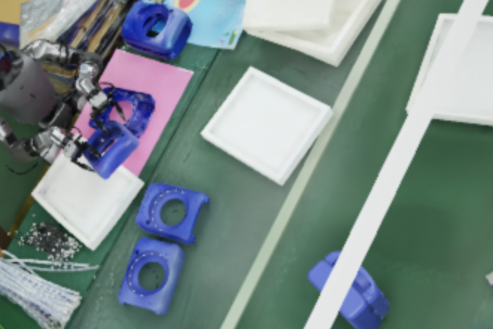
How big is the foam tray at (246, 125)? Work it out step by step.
Physical size: about 28.9 cm
Opposite edges: (241, 162), (291, 87)
Apparent size = sqrt((291 - 241)^2 + (162 - 87)^2) = 90 px
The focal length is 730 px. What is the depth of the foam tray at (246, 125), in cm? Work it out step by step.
Depth = focal length * physical size / apparent size = 730 * 28.9 / 90 = 234.4 cm
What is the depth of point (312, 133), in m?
2.25
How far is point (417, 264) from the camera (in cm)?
202.8
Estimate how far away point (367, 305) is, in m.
1.83
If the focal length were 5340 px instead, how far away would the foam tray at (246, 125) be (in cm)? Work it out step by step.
Depth = focal length * physical size / apparent size = 5340 * 28.9 / 90 = 1714.7 cm
